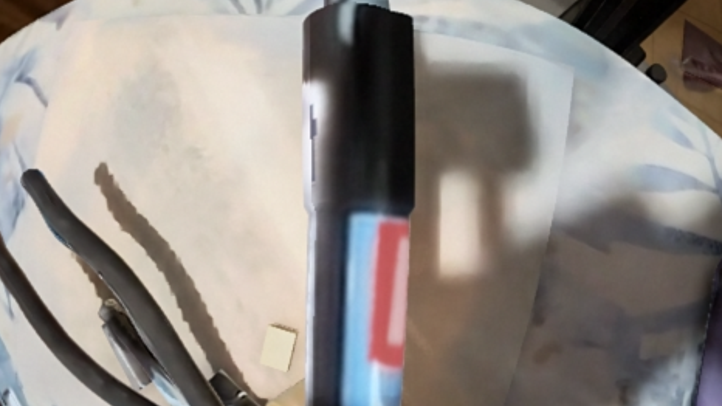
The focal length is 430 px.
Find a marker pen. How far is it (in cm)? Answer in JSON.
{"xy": [347, 50], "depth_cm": 7.7}
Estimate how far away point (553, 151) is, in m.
0.169
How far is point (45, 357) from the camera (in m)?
0.212
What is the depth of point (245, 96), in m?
0.186
